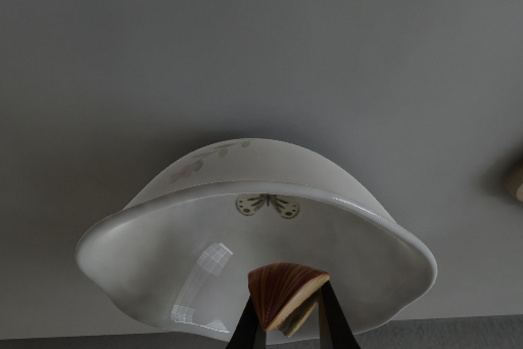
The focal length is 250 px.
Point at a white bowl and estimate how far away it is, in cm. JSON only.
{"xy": [197, 208], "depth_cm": 12.8}
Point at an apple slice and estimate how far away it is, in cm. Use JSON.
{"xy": [292, 295], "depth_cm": 6.8}
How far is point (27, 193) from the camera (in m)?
0.138
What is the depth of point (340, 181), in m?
0.072
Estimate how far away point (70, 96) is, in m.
0.099
